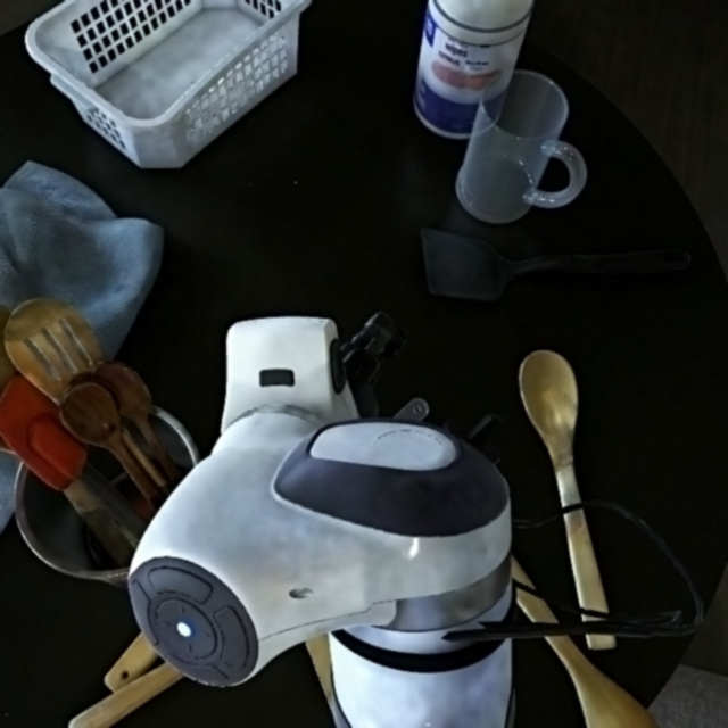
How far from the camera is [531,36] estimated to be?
6.647 feet

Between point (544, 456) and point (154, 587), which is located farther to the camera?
point (544, 456)

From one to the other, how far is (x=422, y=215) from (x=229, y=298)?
24.5 centimetres

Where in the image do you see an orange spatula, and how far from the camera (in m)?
[60, 468], 0.613 m

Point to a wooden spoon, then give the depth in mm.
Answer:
(552, 383), 834 mm

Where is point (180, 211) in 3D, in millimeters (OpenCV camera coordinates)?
(-211, -176, 899)

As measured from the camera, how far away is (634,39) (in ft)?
6.70

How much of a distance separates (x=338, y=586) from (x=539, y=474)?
0.50 m

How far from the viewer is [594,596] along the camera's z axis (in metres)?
0.75

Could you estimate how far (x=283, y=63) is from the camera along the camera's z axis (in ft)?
3.23

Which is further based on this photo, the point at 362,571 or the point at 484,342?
the point at 484,342

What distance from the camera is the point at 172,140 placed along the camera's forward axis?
2.829 ft

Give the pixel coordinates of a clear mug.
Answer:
(496, 166)

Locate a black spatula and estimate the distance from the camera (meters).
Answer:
(480,264), 0.880 meters

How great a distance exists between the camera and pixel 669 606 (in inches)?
29.87

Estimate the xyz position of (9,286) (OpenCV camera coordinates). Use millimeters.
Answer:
(-371, -82, 820)

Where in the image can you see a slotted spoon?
(35, 312)

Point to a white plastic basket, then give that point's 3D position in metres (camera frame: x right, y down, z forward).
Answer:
(208,44), at (-0.196, -0.403, 0.989)

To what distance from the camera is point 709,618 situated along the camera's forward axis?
149.4 cm

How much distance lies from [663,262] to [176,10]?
0.67 meters

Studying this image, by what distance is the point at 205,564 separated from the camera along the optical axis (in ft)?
1.08

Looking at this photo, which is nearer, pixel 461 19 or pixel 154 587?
pixel 154 587

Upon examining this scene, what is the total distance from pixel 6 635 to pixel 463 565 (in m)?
0.55
